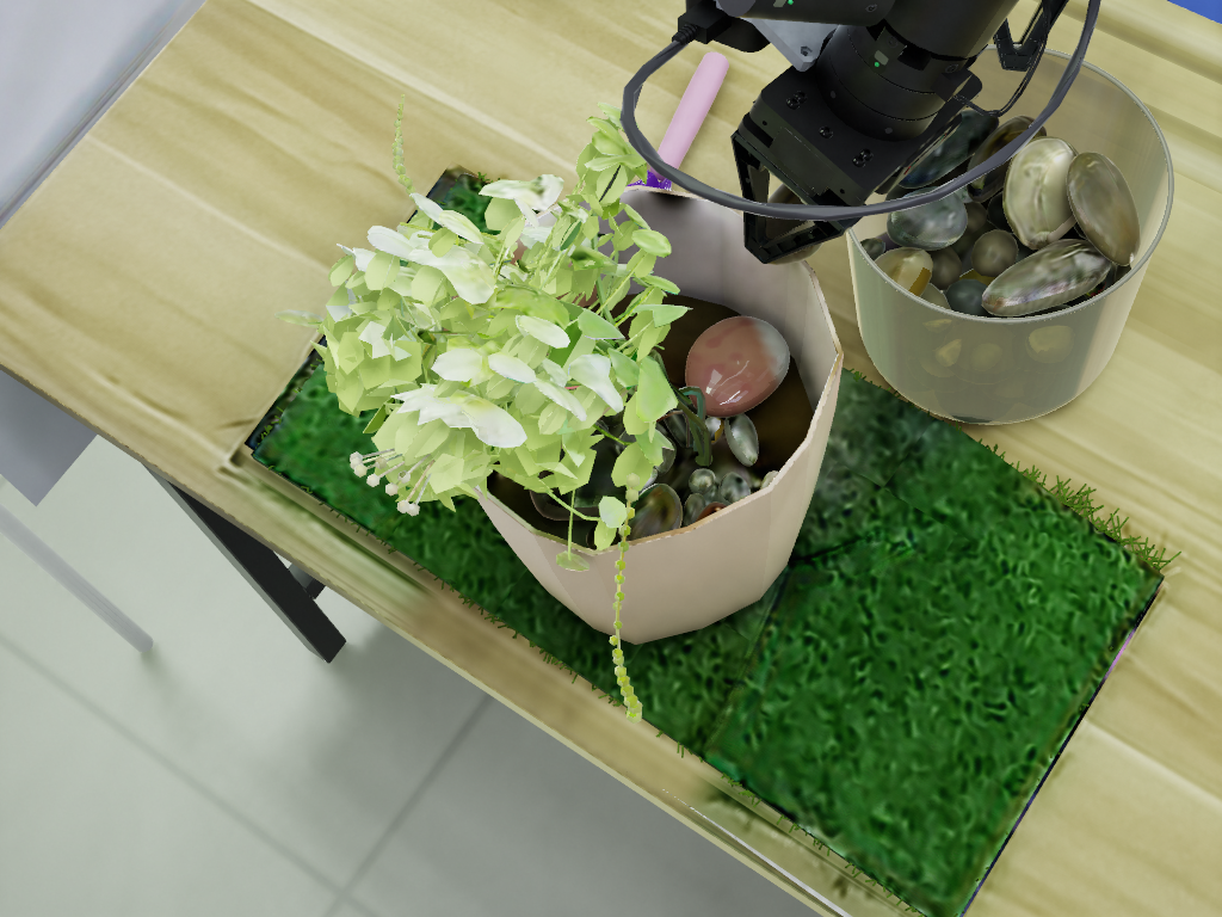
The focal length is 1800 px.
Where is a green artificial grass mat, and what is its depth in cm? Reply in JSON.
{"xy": [909, 703], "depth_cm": 97.0}
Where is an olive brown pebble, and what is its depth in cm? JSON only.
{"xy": [1102, 207], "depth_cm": 95.9}
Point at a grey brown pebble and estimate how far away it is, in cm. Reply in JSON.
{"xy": [1062, 263], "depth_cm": 96.1}
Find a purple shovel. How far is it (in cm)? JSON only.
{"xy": [702, 92], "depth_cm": 113.5}
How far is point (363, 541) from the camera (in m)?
1.060
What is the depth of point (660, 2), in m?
1.195
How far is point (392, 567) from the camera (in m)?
1.051
